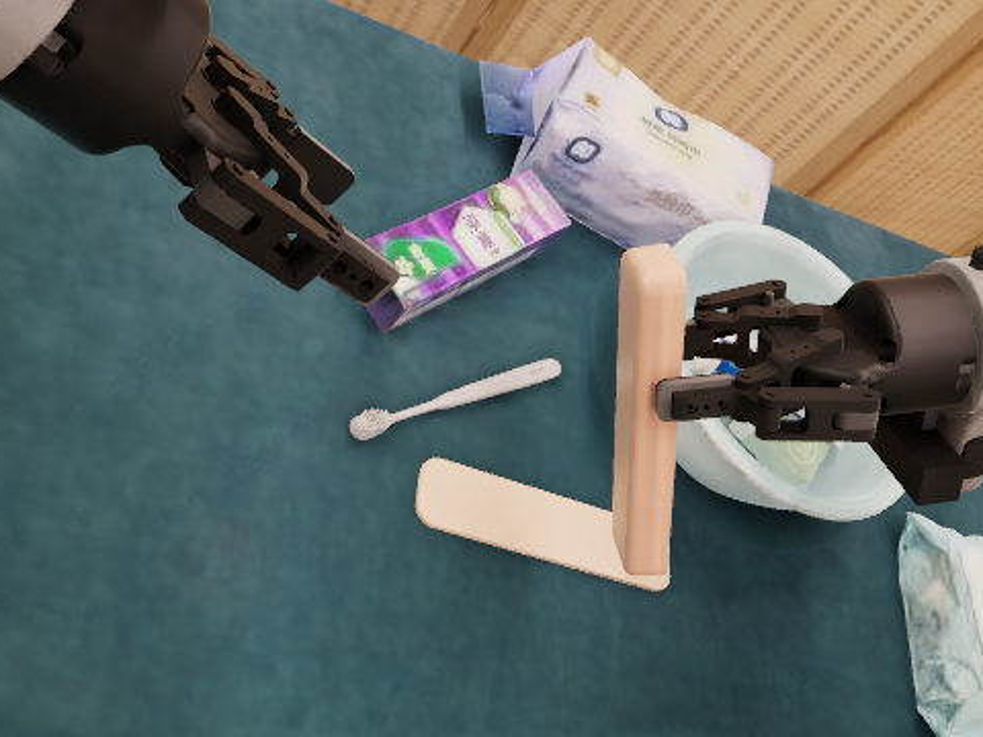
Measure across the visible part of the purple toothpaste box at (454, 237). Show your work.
Real size ≈ 6.3 cm
Endpoints: (439, 208), (478, 284)
Size in pixels = √((478 - 439)² + (284 - 208)²) = 85 px
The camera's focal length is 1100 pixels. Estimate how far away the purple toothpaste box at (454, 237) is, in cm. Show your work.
Depth = focal length · real size / size in pixels = 1100 · 6.3 / 85 = 81.5 cm
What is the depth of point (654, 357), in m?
0.548
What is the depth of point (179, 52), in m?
0.383
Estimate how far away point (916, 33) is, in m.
1.336
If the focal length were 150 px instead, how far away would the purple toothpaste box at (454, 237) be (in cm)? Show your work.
Depth = focal length · real size / size in pixels = 150 · 6.3 / 85 = 11.1 cm
